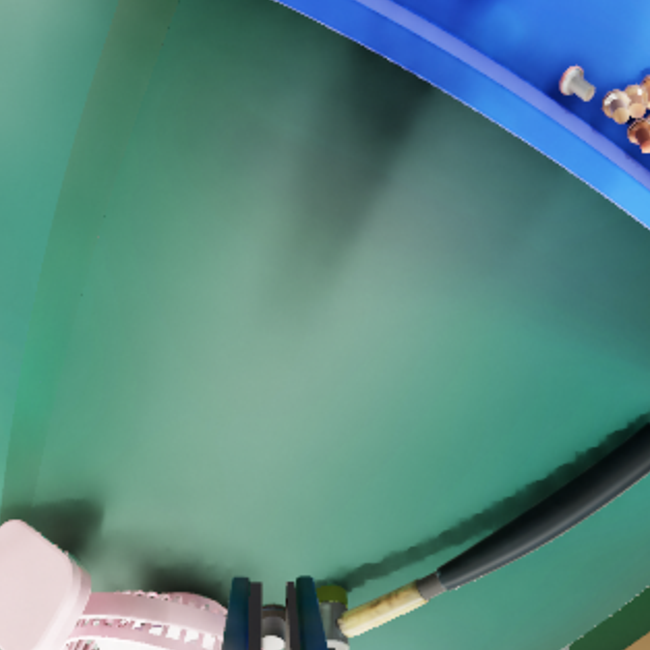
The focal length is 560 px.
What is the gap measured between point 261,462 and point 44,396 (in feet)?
0.415

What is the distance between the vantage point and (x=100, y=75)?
0.637ft

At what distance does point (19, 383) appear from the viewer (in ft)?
0.923

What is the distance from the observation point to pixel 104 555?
360 mm

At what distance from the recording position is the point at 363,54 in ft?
0.616

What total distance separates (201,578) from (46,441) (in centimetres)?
14.6

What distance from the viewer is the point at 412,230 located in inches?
8.76

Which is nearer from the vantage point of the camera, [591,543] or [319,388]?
[319,388]

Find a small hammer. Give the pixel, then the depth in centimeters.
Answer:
(597, 485), 26.2 centimeters

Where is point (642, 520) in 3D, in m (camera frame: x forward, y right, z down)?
(0.314, 0.209, 0.135)

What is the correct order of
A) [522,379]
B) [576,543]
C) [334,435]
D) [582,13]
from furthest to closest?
[576,543]
[334,435]
[522,379]
[582,13]

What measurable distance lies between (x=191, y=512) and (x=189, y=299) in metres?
0.150

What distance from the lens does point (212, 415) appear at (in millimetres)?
279

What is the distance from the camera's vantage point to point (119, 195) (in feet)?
0.725

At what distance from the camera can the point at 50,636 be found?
25.7 cm

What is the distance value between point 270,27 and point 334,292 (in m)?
0.113

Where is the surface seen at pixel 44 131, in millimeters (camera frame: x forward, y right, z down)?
(207, -121, -81)

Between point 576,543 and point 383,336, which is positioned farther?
point 576,543
